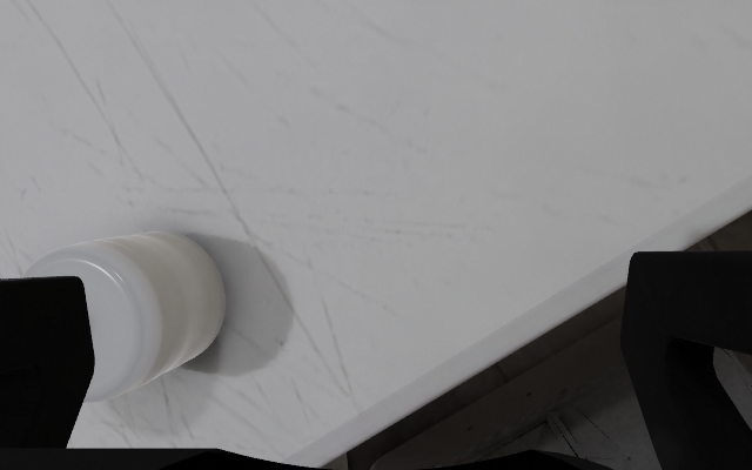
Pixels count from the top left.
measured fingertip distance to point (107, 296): 15.3 cm
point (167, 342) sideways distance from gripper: 6.7 cm to the left
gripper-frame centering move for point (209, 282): 6.0 cm to the left; 6.4 cm down
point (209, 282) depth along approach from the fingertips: 15.8 cm
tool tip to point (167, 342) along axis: 12.3 cm
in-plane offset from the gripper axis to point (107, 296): 8.3 cm to the left; 5.2 cm down
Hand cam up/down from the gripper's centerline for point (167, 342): down
